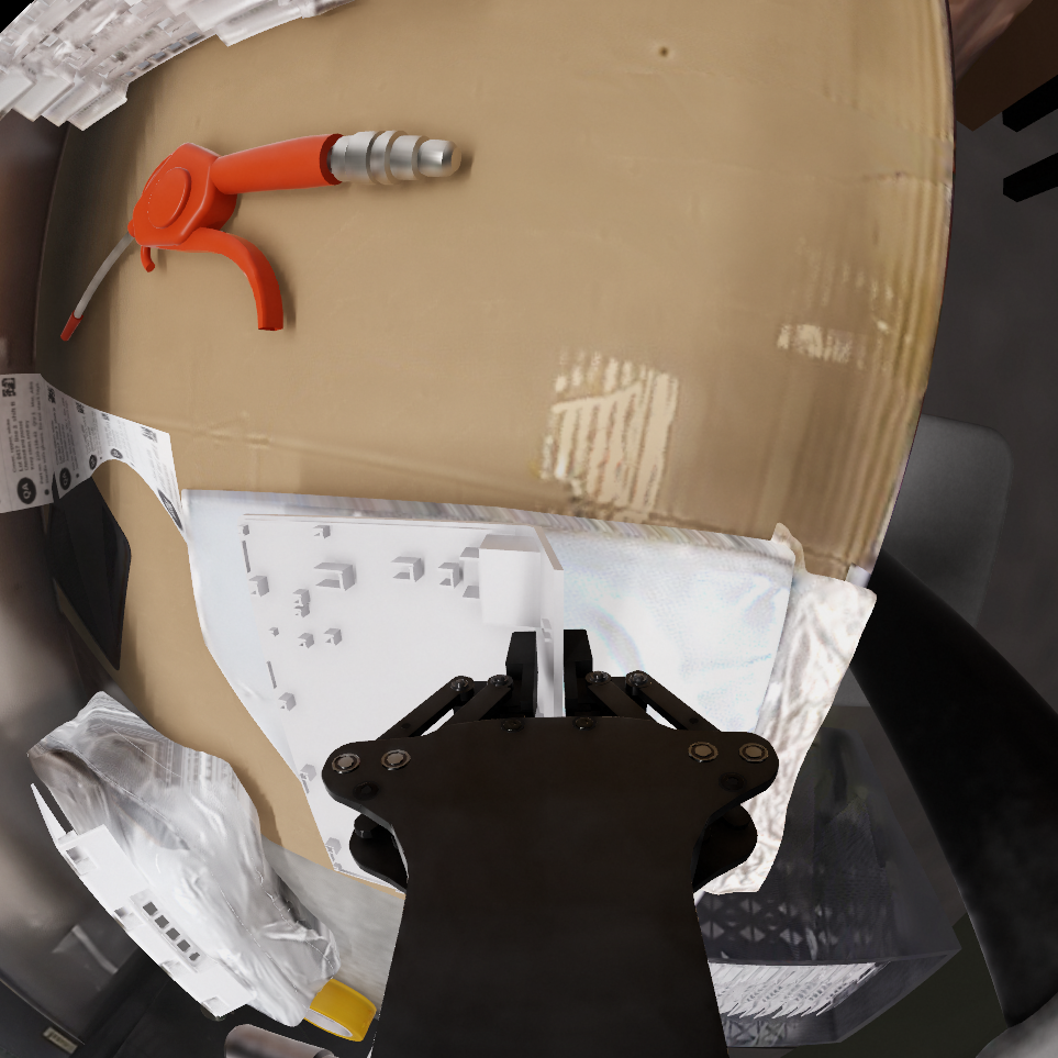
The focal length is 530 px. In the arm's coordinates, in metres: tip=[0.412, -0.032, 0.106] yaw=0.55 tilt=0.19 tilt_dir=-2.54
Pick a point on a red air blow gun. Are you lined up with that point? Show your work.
Red air blow gun: at (192, 195)
Spot straight below the gripper: (573, 588)
Error right in the image ≈ -0.178 m
Error up in the image ≈ 0.189 m
Image right, in the arm's axes = (cos(yaw), sin(yaw)) = (cos(0.55), sin(0.55)) = (0.853, 0.523)
Image up, in the arm's axes = (-sin(yaw), cos(yaw)) = (-0.523, 0.853)
Move = error right × image right + error up × image up = -0.178 × (0.853, 0.523) + 0.189 × (-0.523, 0.853) = (-0.251, 0.068) m
New position = tip + move = (0.412, -0.032) + (-0.251, 0.068) = (0.161, 0.036) m
Length of the move = √((-0.251)² + 0.068²) = 0.260 m
Lined up (within 0.02 m)? 0.260 ≥ 0.02, so no
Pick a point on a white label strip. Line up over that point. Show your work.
White label strip: at (60, 436)
Spot straight below the gripper: (573, 588)
Error right in the image ≈ -0.373 m
Error up in the image ≈ 0.081 m
Image right, in the arm's axes = (cos(yaw), sin(yaw)) = (cos(0.55), sin(0.55)) = (0.853, 0.523)
Image up, in the arm's axes = (-sin(yaw), cos(yaw)) = (-0.523, 0.853)
Move = error right × image right + error up × image up = -0.373 × (0.853, 0.523) + 0.081 × (-0.523, 0.853) = (-0.361, -0.126) m
New position = tip + move = (0.412, -0.032) + (-0.361, -0.126) = (0.051, -0.158) m
Length of the move = √((-0.361)² + (-0.126)²) = 0.382 m
Lined up before the move (within 0.02 m)? 0.382 ≥ 0.02, so no
